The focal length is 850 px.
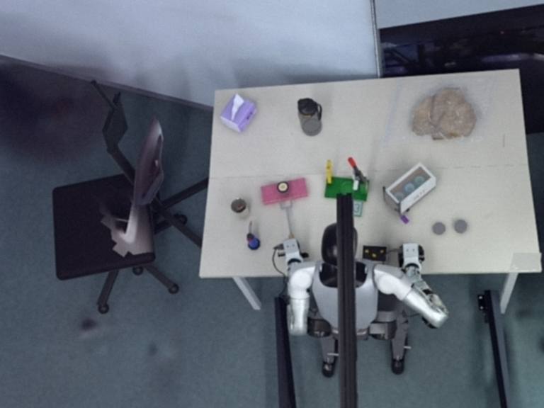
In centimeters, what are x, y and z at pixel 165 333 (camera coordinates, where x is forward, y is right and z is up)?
(390.1, -48.7, -59.4)

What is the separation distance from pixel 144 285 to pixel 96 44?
116.7 cm

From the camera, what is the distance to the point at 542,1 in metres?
2.964

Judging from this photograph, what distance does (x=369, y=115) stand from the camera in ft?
10.793

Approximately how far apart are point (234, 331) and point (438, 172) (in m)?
1.255

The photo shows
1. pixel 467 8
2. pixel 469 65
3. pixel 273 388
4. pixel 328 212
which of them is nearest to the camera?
pixel 467 8

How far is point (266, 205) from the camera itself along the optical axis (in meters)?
3.216

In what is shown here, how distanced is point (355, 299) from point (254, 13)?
5.364 feet

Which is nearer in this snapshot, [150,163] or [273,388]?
[150,163]

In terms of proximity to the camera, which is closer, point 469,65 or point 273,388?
point 469,65

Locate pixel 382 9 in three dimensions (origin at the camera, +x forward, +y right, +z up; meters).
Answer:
(2.939, 0.382, 0.670)

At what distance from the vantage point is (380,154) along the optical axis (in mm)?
3219

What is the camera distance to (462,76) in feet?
10.787

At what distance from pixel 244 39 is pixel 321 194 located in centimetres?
77.7

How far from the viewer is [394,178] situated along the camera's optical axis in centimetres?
317.5

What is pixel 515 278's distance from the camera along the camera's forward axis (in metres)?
3.215

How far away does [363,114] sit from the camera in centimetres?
329.5
